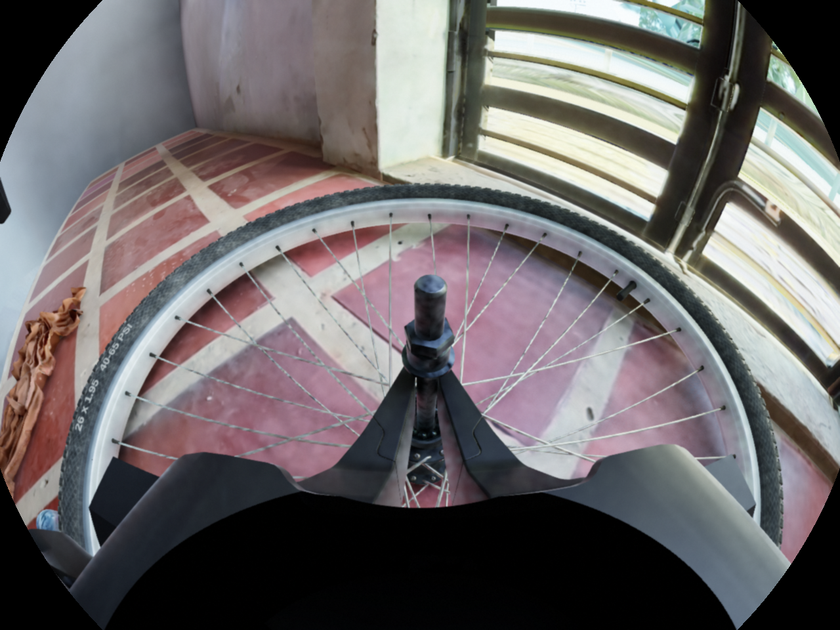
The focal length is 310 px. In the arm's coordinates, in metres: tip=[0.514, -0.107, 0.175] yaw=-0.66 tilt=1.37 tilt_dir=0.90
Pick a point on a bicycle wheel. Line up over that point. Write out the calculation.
Bicycle wheel: at (167, 308)
Going straight down, the gripper lands at: (417, 453)
Offset right in the picture: about -0.252 m
Offset up in the picture: about 0.096 m
Picture right, in the arm's axes = (cos(yaw), sin(yaw)) = (cos(-0.66), sin(-0.66)) = (0.790, -0.613)
Picture up, in the arm's axes = (-sin(yaw), cos(yaw)) = (0.613, 0.790)
Move = offset right * picture right + offset up * picture up = -0.252 * (0.790, -0.613) + 0.096 * (0.613, 0.790) = (-0.140, 0.230) m
Target = tip + move = (0.514, -0.107) + (-0.140, 0.230) = (0.374, 0.123) m
Distance to move = sqrt((-0.140)^2 + 0.230^2) = 0.269 m
Lined up already (within 0.02 m)? 0.269 >= 0.02, so no
